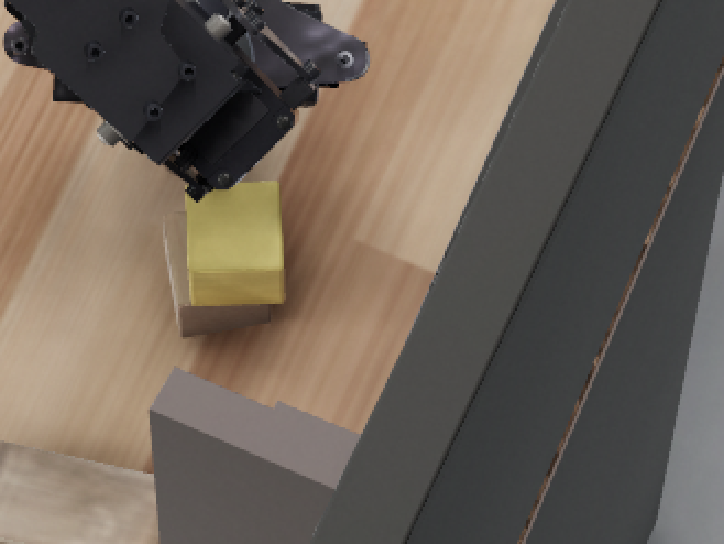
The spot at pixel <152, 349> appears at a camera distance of 1.59 metres.
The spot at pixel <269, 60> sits 1.49 metres from the camera.
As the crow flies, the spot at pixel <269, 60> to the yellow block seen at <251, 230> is 0.07 metres.
